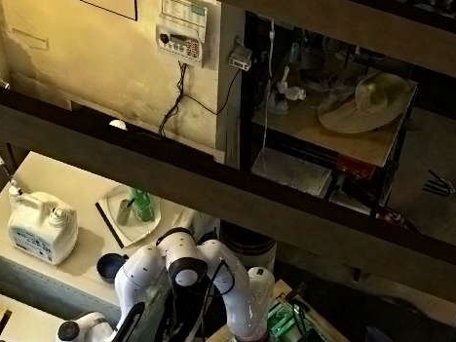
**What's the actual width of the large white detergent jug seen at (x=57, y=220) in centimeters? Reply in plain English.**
I'd say 25cm.

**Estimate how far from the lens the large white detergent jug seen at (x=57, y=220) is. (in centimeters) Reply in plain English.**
Estimated at 359cm.

